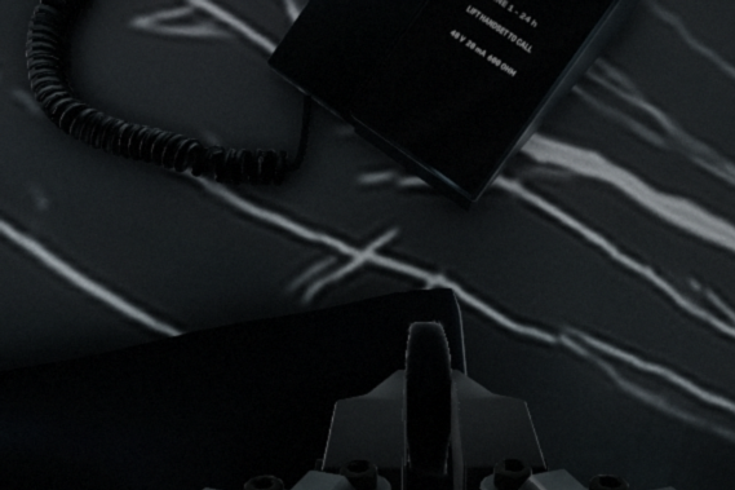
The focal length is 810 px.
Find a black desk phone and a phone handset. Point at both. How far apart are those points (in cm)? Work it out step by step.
Black desk phone: at (441, 100), depth ≈ 36.0 cm
Phone handset: at (320, 40), depth ≈ 36.7 cm
Gap across the image ≈ 6.2 cm
Depth gap = 36.7 - 36.0 = 0.7 cm
Distance = √(gap across the image² + depth gap²) = √(6.2² + 0.7²) = 6.2 cm
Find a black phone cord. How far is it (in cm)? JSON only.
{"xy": [48, 79], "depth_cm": 36.7}
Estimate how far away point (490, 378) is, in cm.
35.1
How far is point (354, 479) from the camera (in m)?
0.111
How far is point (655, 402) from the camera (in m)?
0.355
